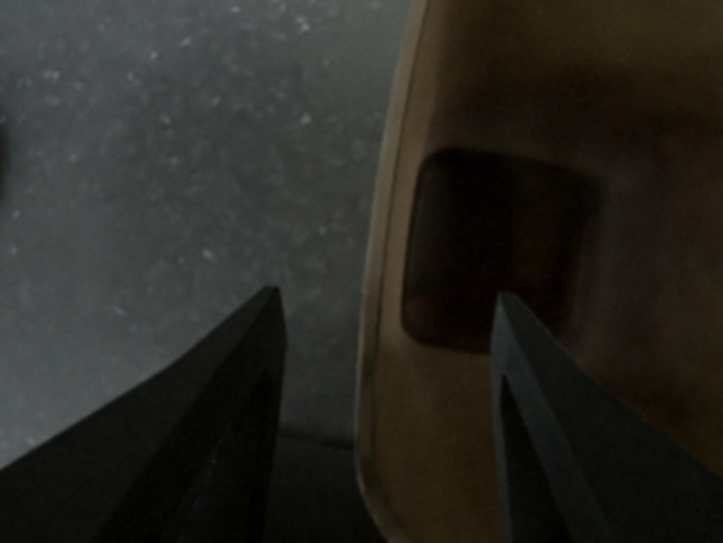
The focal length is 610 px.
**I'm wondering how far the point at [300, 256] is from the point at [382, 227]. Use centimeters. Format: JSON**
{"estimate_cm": 26.9}

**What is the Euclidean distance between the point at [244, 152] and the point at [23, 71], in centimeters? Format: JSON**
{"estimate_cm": 18.2}

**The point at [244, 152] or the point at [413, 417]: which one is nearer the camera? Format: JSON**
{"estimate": "point at [413, 417]"}

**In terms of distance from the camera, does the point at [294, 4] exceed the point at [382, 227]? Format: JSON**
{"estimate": true}

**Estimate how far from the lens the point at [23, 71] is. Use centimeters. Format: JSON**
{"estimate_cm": 38.3}

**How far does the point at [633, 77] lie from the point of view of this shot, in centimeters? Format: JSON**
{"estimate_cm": 24.7}

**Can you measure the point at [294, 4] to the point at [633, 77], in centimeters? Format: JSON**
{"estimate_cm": 24.5}

